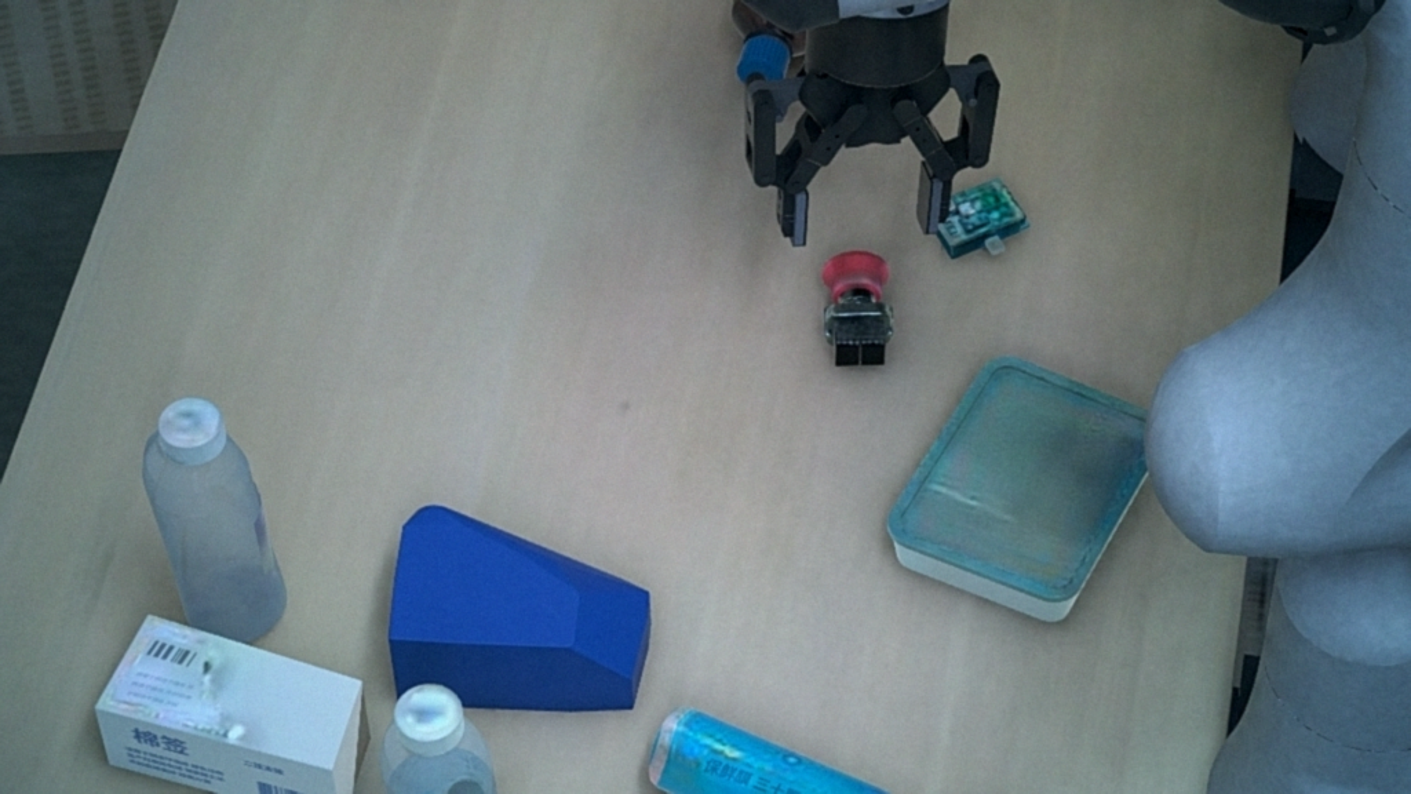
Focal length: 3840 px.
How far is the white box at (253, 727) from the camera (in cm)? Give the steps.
Physical span ≈ 13.9 cm
Opposite edges: (108, 682), (362, 761)
Apparent span = √((362 - 108)² + (761 - 682)²) = 266 px
Distance from the camera = focal length × physical span / apparent span = 3840 × 13.9 / 266 = 200.7 cm
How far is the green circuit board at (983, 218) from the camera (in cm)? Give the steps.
Physical span ≈ 5.1 cm
Opposite edges: (942, 245), (1015, 199)
Apparent span = √((1015 - 942)² + (245 - 199)²) = 86 px
Distance from the camera = focal length × physical span / apparent span = 3840 × 5.1 / 86 = 227.7 cm
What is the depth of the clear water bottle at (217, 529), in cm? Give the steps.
Physical span ≈ 5.6 cm
Opposite edges: (164, 546), (264, 515)
Apparent span = √((264 - 164)² + (546 - 515)²) = 105 px
Distance from the camera = focal length × physical span / apparent span = 3840 × 5.6 / 105 = 204.8 cm
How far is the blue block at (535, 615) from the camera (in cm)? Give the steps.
Physical span ≈ 14.0 cm
Opposite edges: (391, 600), (650, 627)
Apparent span = √((650 - 391)² + (627 - 600)²) = 260 px
Distance from the camera = focal length × physical span / apparent span = 3840 × 14.0 / 260 = 206.8 cm
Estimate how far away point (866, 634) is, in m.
2.094
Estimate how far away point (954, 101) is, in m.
2.333
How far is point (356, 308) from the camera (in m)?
2.241
